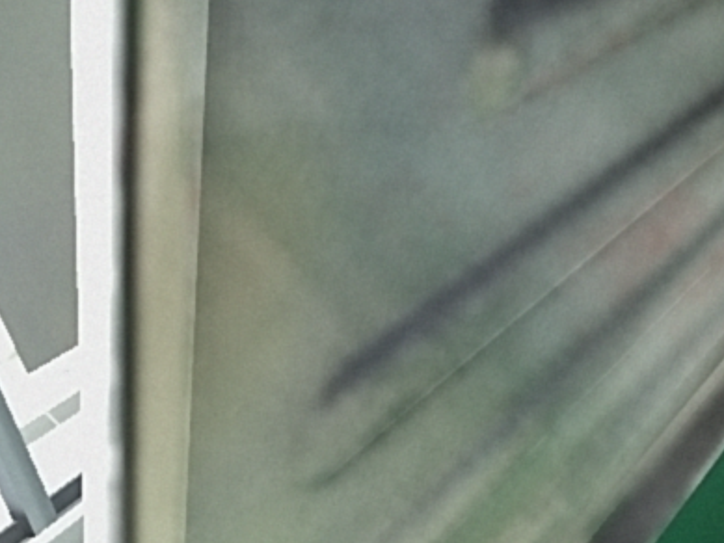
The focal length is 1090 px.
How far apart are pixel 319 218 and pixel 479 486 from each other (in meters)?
0.089

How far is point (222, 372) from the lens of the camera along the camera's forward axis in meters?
0.109

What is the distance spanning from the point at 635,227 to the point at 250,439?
11.9 cm

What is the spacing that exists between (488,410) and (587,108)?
0.052 m

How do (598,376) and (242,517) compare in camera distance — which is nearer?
(242,517)

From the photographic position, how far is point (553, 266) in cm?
17.4

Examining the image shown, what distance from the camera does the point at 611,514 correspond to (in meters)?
0.303

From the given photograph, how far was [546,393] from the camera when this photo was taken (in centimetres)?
20.5

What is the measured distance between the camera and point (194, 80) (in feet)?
0.222

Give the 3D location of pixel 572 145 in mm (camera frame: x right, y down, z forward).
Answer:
(31, -19, 168)

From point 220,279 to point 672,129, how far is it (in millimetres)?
127

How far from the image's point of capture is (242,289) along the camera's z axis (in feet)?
0.347

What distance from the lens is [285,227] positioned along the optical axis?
10.8 centimetres

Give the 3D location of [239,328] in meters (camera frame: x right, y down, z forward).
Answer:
(-0.012, 0.006, 0.108)

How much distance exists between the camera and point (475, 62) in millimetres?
129

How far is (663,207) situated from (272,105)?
5.73 inches

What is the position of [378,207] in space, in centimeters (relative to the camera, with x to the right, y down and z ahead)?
(0.2, -0.7, 12.3)

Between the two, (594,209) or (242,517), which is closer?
(242,517)

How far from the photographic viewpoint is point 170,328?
7.6 cm

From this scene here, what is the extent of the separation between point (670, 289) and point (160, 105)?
0.200 m

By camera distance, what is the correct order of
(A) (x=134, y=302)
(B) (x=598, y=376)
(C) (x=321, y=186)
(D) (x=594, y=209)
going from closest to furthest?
(A) (x=134, y=302), (C) (x=321, y=186), (D) (x=594, y=209), (B) (x=598, y=376)

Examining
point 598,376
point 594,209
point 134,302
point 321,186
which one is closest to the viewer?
point 134,302

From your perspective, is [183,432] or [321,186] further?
[321,186]
